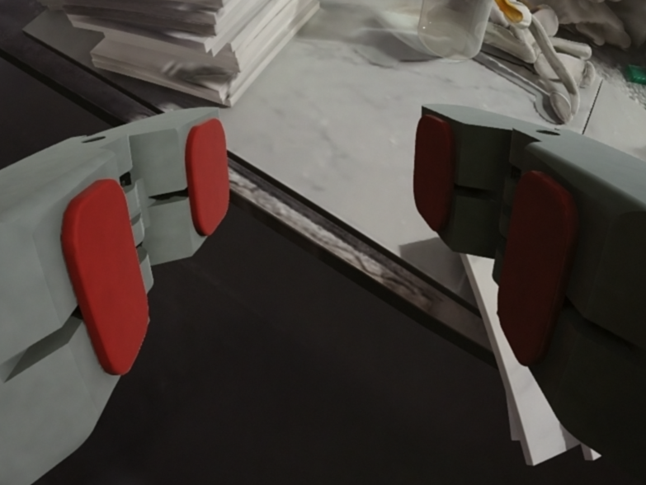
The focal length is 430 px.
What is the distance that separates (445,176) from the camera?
0.106 meters

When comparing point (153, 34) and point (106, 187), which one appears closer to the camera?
point (106, 187)

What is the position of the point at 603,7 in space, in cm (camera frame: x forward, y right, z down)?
(38.6, 32.7, -28.5)

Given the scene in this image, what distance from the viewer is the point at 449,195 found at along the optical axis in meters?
0.107

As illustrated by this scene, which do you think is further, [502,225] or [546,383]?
[502,225]

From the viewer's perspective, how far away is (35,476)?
0.156ft

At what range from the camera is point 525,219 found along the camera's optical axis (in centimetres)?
6.6

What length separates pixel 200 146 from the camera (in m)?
0.108

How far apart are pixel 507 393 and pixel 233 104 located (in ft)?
0.945

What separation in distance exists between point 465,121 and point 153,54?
0.315m

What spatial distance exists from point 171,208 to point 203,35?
0.200 metres

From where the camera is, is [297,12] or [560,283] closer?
[560,283]

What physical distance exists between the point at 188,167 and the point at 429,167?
0.065 m

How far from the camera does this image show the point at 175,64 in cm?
31.8

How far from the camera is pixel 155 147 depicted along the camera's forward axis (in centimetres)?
9.7

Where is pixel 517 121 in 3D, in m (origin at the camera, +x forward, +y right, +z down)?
(0.107, 0.053, -0.034)

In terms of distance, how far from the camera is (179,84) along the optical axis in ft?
1.047
